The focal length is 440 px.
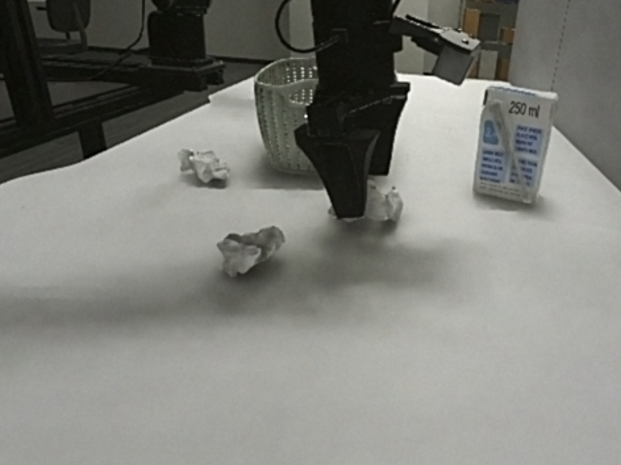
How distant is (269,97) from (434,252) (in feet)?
0.730

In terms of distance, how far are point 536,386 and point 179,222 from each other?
29.2cm

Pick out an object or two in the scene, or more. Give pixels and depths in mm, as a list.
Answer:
- white drink carton (520, 171): 377 mm

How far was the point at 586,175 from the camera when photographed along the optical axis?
17.69 inches

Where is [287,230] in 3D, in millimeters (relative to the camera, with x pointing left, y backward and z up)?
(7, -371, 7)

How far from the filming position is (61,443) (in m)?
0.225

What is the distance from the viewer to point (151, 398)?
239 mm

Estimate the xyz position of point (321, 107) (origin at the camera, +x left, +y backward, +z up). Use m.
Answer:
(-0.013, -0.259, 0.078)

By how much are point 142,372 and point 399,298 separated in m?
0.143

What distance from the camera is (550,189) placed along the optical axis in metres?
0.418

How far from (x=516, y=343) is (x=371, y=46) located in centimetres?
20.8

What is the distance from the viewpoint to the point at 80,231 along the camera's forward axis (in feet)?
1.267

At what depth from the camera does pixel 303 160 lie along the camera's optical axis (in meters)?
0.459

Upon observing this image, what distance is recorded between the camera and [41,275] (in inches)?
13.28

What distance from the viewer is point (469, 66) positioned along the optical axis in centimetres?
25.4
